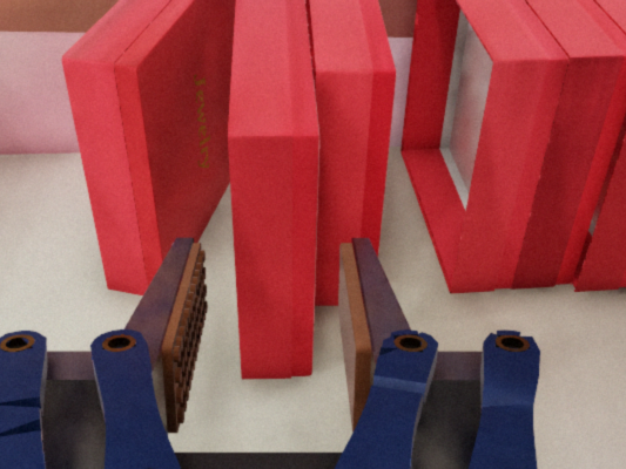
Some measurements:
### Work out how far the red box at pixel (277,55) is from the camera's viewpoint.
21.9 cm.

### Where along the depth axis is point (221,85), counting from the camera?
29.1 cm.

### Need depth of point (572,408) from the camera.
24.1 cm.

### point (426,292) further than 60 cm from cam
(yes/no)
No.

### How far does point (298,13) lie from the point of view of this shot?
24.2 cm.

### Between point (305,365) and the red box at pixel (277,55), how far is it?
9.3 cm.

